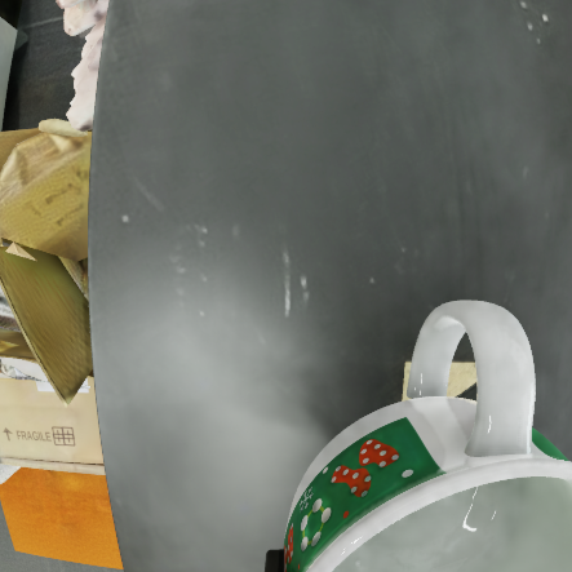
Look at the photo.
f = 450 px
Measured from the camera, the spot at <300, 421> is 24.1 cm away.
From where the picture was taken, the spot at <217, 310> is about 23.6 cm away.
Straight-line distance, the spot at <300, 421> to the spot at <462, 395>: 9.5 cm.
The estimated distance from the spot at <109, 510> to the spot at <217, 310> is 106.9 cm.
